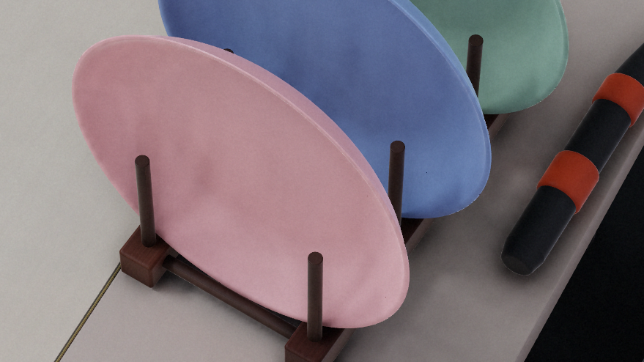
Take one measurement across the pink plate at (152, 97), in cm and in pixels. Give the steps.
Actual size ≈ 19.8 cm
Opposite edges: (86, 50), (402, 303)
Size in the image = sqrt((402 - 86)^2 + (303 - 50)^2) = 405 px
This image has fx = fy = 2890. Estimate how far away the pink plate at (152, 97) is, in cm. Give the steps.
Distance = focal length * actual size / size in the image = 2890 * 19.8 / 405 = 141.3 cm
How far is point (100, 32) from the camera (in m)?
1.601
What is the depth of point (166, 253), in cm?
150.1
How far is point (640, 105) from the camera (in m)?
1.543
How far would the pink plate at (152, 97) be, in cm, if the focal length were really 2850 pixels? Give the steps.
Distance = focal length * actual size / size in the image = 2850 * 19.8 / 405 = 139.3 cm
